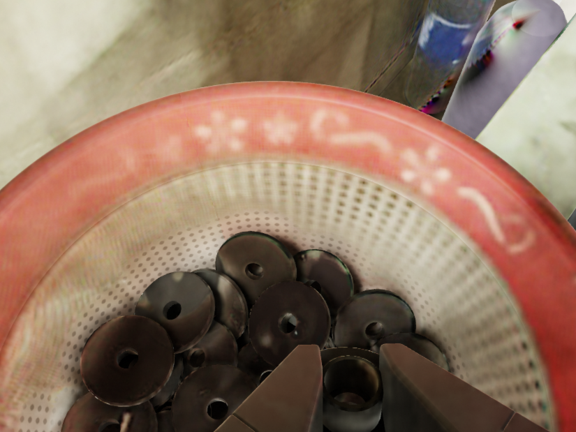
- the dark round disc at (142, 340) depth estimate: 195 mm
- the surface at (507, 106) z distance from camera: 267 mm
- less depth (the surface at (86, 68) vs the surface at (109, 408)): the surface at (109, 408)
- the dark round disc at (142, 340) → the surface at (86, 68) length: 221 mm
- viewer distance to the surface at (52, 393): 185 mm
